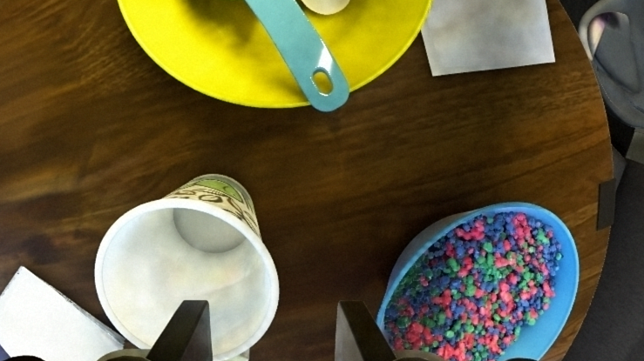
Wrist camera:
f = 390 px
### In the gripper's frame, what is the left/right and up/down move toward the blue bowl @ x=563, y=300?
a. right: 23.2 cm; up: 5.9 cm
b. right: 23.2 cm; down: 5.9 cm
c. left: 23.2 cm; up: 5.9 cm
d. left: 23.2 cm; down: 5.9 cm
b. right: 23.2 cm; down: 5.9 cm

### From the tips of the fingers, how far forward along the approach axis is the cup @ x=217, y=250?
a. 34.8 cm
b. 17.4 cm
b. 17.4 cm

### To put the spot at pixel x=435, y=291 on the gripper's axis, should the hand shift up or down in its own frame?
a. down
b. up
a. down

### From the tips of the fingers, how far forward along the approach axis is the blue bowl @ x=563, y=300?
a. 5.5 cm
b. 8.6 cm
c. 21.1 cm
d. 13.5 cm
d. 13.5 cm

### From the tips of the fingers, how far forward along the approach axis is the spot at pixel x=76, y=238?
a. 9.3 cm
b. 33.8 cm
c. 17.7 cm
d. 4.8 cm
c. 17.7 cm

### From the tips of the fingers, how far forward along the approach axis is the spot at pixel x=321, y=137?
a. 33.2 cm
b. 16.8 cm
b. 16.8 cm

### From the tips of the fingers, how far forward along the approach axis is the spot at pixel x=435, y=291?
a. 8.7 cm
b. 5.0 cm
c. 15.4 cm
c. 15.4 cm

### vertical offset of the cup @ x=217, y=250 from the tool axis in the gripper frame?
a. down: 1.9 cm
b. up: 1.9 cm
a. down: 1.9 cm

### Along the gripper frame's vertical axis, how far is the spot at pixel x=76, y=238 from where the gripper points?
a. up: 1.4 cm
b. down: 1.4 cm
b. down: 1.4 cm

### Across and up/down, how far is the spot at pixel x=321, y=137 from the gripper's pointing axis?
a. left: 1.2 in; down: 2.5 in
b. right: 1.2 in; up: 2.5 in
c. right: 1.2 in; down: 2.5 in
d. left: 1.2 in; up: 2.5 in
b. right: 1.2 in; up: 2.5 in

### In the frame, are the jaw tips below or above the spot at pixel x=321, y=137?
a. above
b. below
b. below

